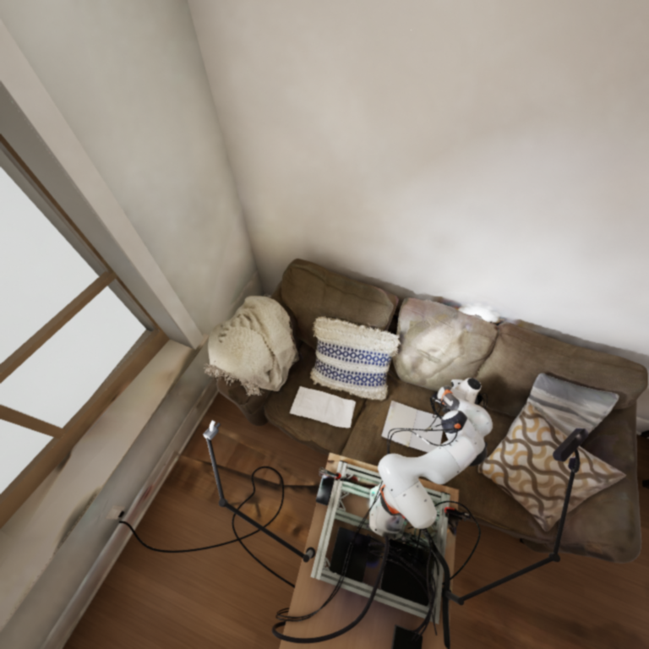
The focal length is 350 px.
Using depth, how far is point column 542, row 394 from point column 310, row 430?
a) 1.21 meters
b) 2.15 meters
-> a) 1.21 meters
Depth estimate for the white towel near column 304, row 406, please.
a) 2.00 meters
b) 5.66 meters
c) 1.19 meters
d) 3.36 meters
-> a) 2.00 meters
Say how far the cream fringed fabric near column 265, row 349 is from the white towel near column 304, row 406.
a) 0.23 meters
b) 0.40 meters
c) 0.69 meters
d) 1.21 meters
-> b) 0.40 meters
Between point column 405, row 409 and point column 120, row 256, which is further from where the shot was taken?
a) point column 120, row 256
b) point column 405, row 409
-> b) point column 405, row 409
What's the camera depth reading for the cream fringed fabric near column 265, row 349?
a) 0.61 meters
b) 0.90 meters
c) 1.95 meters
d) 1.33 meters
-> c) 1.95 meters
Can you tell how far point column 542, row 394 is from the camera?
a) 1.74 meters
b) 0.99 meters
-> a) 1.74 meters
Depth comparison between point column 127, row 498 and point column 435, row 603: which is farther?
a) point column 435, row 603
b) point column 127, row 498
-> b) point column 127, row 498
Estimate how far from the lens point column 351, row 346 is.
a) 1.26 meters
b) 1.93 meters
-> b) 1.93 meters
